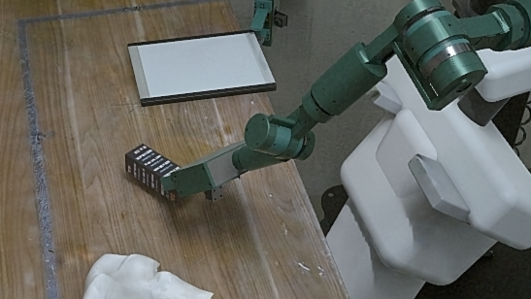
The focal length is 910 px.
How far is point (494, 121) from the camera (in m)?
1.880
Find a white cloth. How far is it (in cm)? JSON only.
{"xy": [125, 296], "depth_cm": 145.8}
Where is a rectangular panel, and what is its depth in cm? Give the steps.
Position in the image: (195, 76)
Edge pixels: (134, 75), (265, 59)
Span in the image = √((265 − 134)² + (75 − 59)²) = 132 px
True span ≈ 28.0 cm
Distance from the camera = focal length × true span / span in the image = 910 × 28.0 / 132 = 193.0 cm
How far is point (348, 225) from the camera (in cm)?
197.7
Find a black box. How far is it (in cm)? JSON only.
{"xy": [157, 165], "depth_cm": 160.7}
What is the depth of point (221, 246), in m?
1.539
